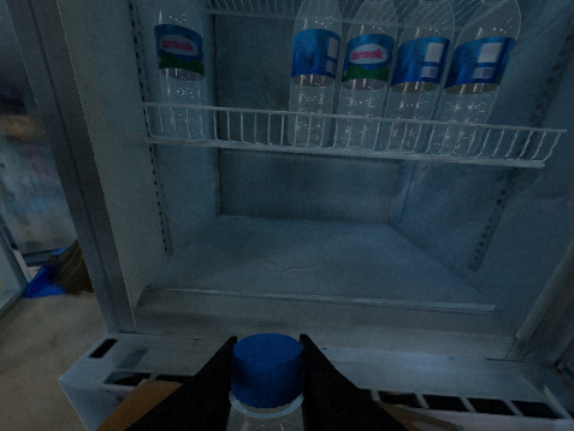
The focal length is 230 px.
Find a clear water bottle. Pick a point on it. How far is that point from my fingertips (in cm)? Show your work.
Where the fingertips would meet: at (268, 347), depth: about 11.1 cm
Clear water bottle: at (178, 57), depth: about 26.6 cm
Forward = object depth - fingertip depth = 26.6 - 11.1 = 15.5 cm
Right of the fingertips: about -11.2 cm
Down from the fingertips: about -26.7 cm
Total distance = sqrt(forward^2 + right^2 + down^2) = sqrt(15.5^2 + (-11.2)^2 + (-26.7)^2) = 32.8 cm
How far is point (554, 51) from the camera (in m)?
0.293
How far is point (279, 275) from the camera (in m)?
0.397
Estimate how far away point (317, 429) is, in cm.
8.4
